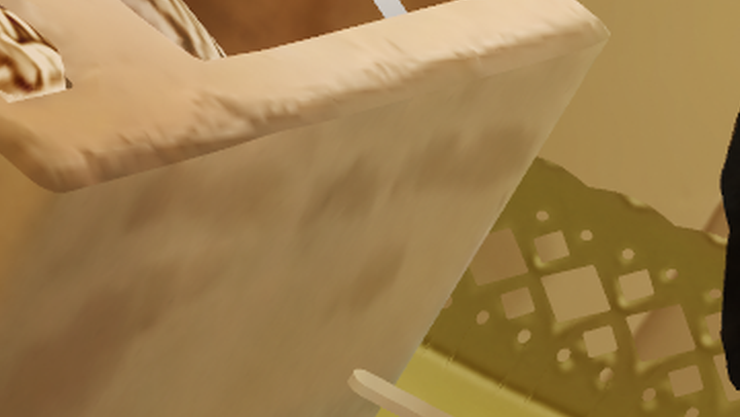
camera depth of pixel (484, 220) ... 29.9 in
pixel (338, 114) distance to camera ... 25.7 in
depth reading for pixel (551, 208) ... 40.1 in
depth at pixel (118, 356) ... 25.4 in
